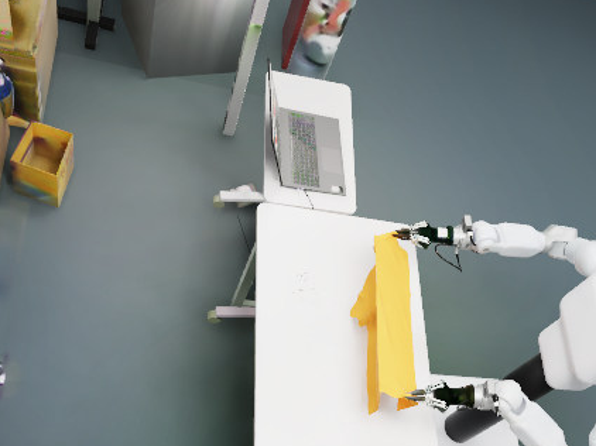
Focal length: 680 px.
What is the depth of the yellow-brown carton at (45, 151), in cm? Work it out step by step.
Actual size: about 31.6 cm
Edges: (30, 197), (54, 127)
Size in the image = sqrt((54 - 30)^2 + (197 - 127)^2) = 74 px
Depth = focal length * actual size / size in the image = 680 * 31.6 / 74 = 290.4 cm
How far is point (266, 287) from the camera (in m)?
2.249
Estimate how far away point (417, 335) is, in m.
2.370
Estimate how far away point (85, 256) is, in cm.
289.6
